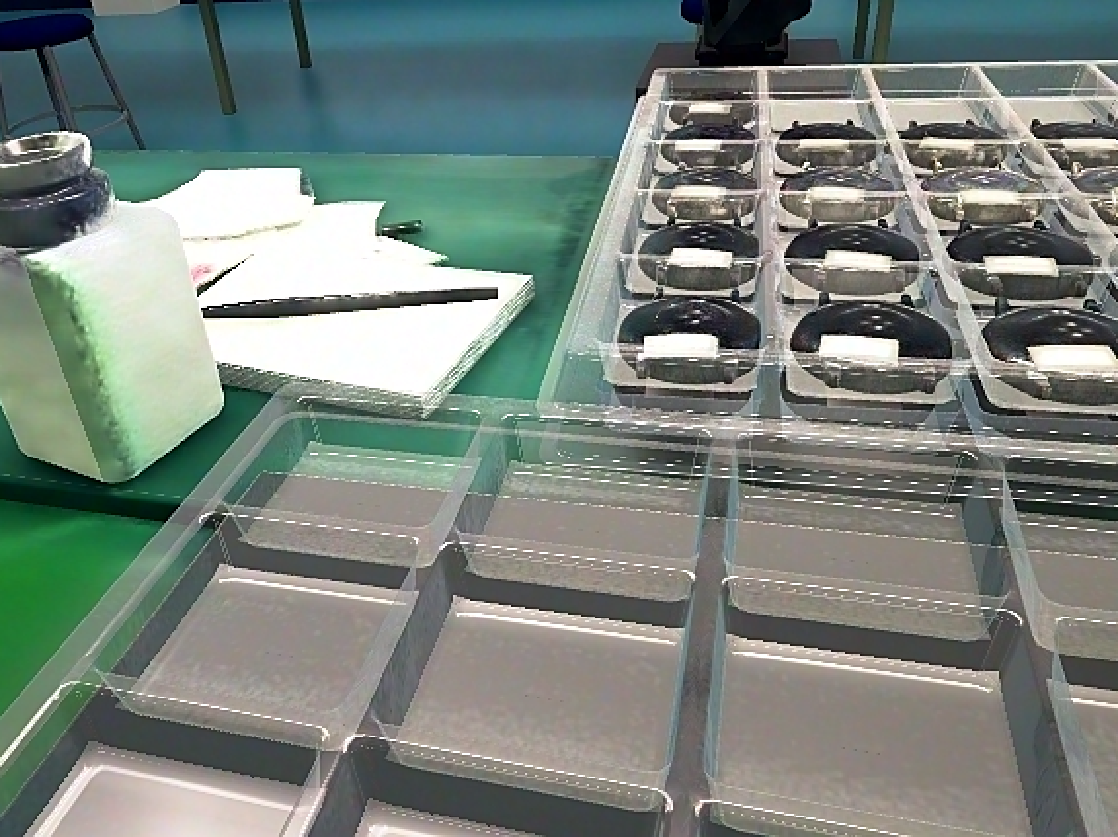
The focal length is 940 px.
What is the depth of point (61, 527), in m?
0.295
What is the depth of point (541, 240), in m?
0.437
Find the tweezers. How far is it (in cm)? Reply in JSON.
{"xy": [457, 295], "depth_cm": 36.3}
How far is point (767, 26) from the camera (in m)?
0.320
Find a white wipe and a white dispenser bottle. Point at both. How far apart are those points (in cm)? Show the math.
White wipe: at (207, 196), depth ~ 50.6 cm
White dispenser bottle: at (82, 311), depth ~ 26.8 cm
Difference across the image ~ 8.5 cm
Depth difference = 50.6 - 26.8 = 23.8 cm
Total distance = sqrt(difference across the image**2 + depth difference**2) = sqrt(8.5**2 + 23.8**2) = 25.3 cm
